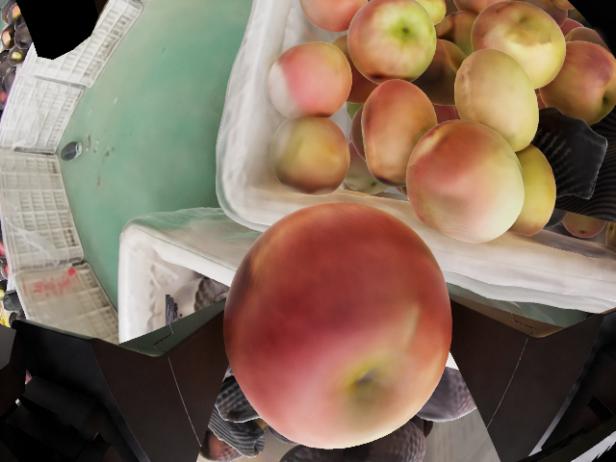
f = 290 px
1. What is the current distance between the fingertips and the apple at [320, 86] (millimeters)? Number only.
163
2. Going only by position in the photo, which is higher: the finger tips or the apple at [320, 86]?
the apple at [320, 86]
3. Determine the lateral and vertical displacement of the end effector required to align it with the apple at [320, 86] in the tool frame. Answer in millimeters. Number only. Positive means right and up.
[-1, 114]
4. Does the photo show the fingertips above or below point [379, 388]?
above
